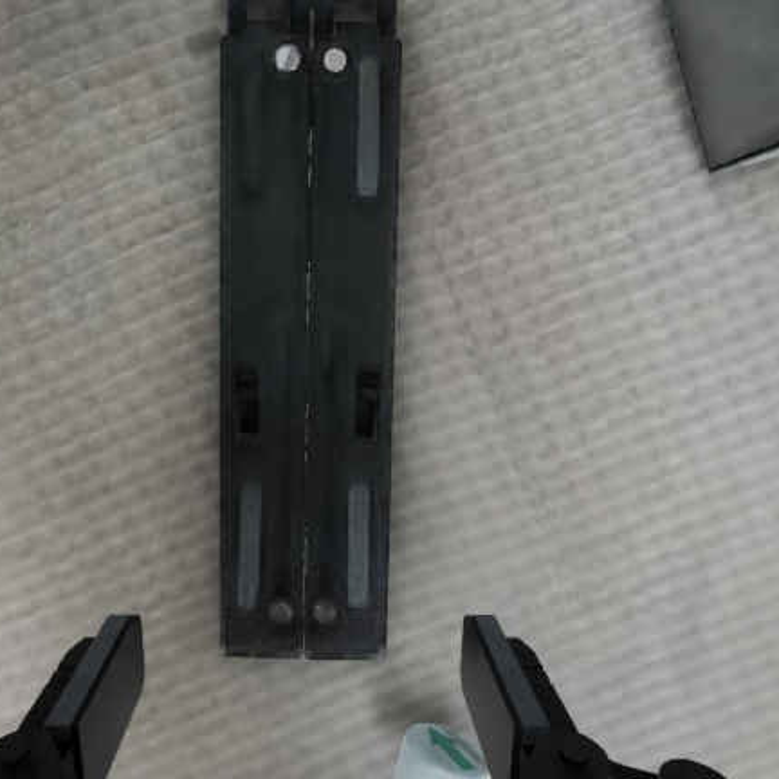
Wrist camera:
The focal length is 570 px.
The range from the camera to the black folding stand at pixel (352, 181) is 8 inches.
Measured from the fingertips, the spot at pixel (475, 320) is 5 inches away.
In the end effector frame, the vertical misalignment between the approach axis and the black folding stand is 5 inches up.
Depth-wise, along the approach, the spot at pixel (350, 614) lies in front of the fingers by 2 inches.
In the photo, the black folding stand is found to the right of the gripper.
